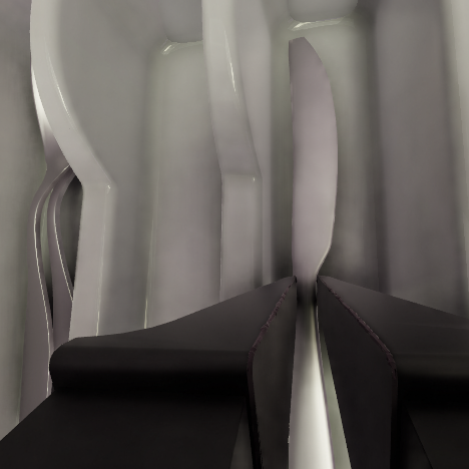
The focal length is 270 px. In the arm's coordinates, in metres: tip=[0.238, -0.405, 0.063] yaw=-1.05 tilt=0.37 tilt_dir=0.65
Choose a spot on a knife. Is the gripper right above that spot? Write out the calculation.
Knife: pixel (306, 148)
Spot straight below the gripper: (306, 286)
Offset right in the picture ≈ 0.002 m
Offset up in the picture ≈ 0.060 m
Picture right, in the arm's axes = (cos(yaw), sin(yaw)) = (cos(-1.05), sin(-1.05)) = (0.498, -0.867)
Picture up, in the arm's axes = (-sin(yaw), cos(yaw)) = (0.867, 0.498)
Move = offset right × picture right + offset up × picture up = 0.002 × (0.498, -0.867) + 0.060 × (0.867, 0.498) = (0.053, 0.028) m
New position = tip + move = (0.238, -0.405) + (0.053, 0.028) = (0.291, -0.377) m
Distance to move = √(0.053² + 0.028²) = 0.060 m
Lined up (within 0.02 m)? 0.060 ≥ 0.02, so no
